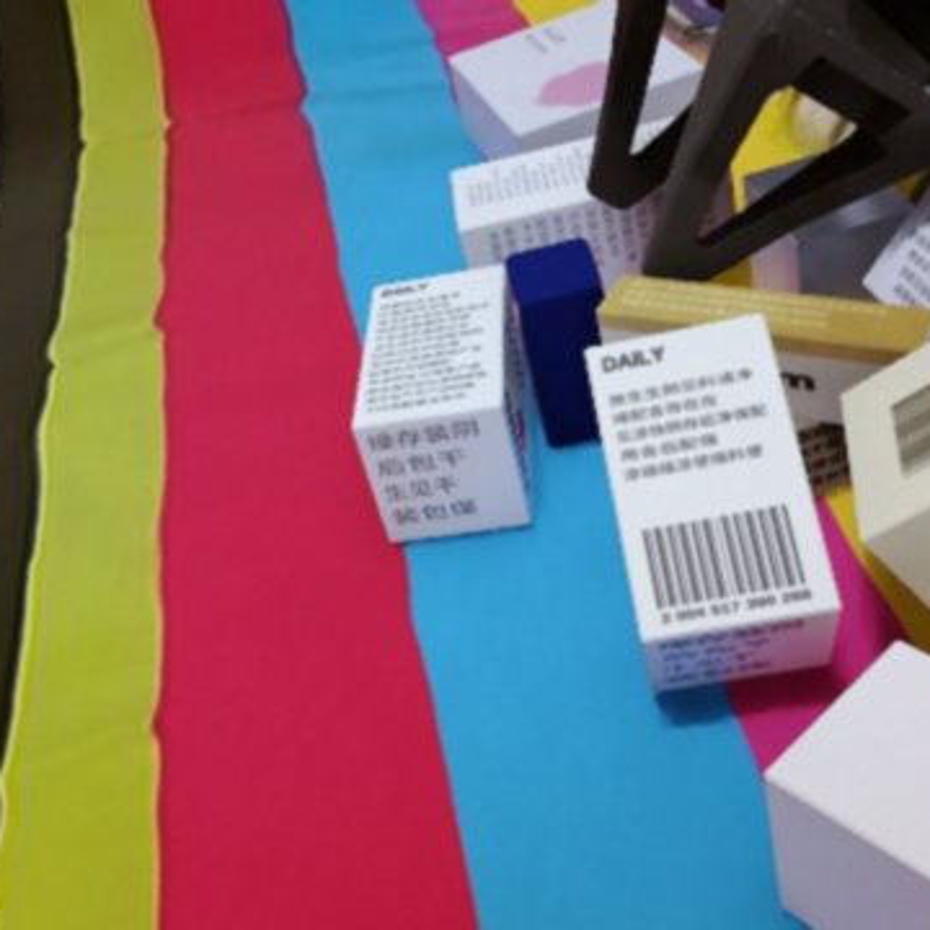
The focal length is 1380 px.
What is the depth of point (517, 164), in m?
0.451
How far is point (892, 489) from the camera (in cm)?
27.6
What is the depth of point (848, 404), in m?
0.305
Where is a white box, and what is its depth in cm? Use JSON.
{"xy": [685, 502], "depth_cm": 28.9}
